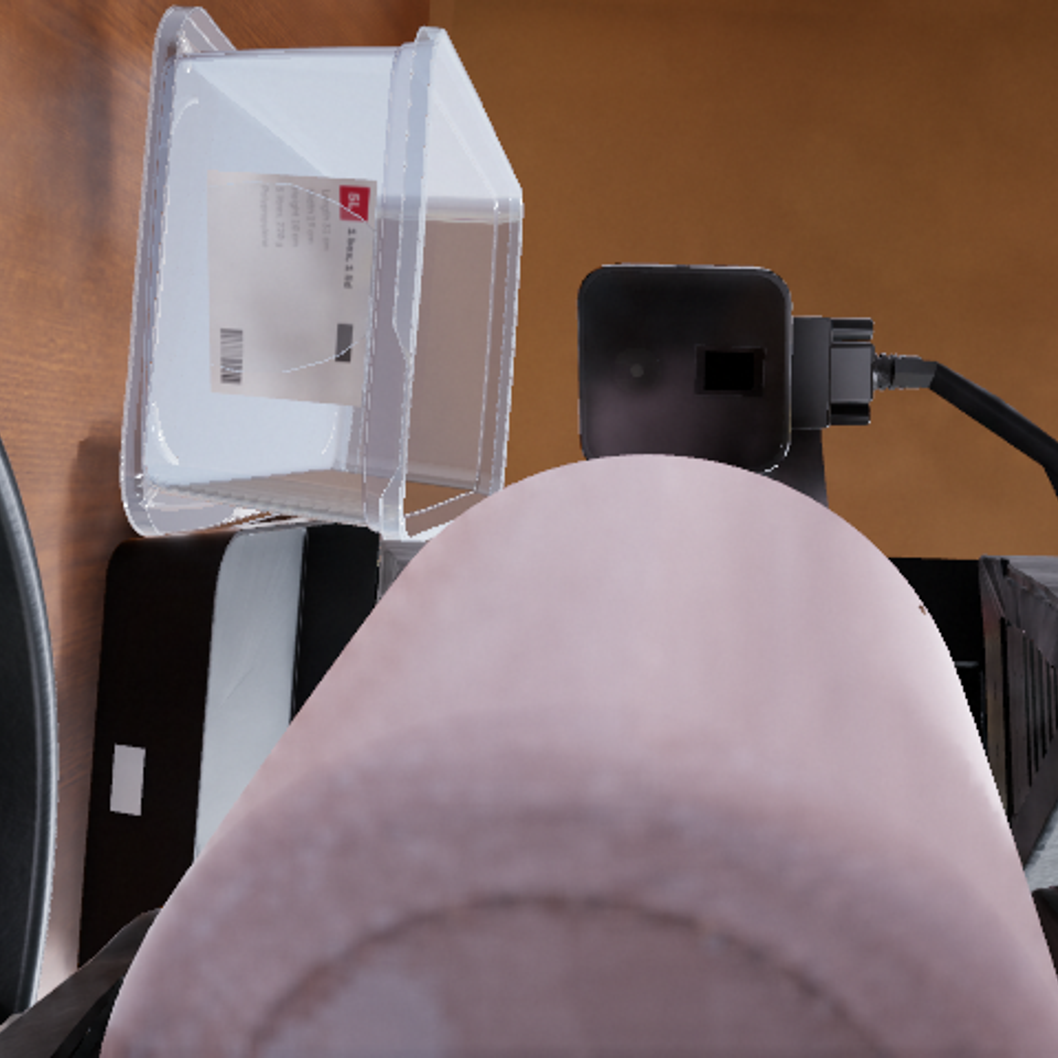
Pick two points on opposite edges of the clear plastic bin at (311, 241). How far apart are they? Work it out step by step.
Real span: about 16.5 cm
Edges: (320, 519), (359, 46)
Apparent span = sqrt((359 - 320)^2 + (519 - 46)^2) = 475 px
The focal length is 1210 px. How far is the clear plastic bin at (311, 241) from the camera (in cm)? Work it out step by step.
Depth = focal length * real span / apparent span = 1210 * 16.5 / 475 = 42.0 cm
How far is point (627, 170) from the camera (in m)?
0.91
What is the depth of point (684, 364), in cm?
24.5
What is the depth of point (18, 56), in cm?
34.8
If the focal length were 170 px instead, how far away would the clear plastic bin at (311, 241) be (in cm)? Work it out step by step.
Depth = focal length * real span / apparent span = 170 * 16.5 / 475 = 5.9 cm
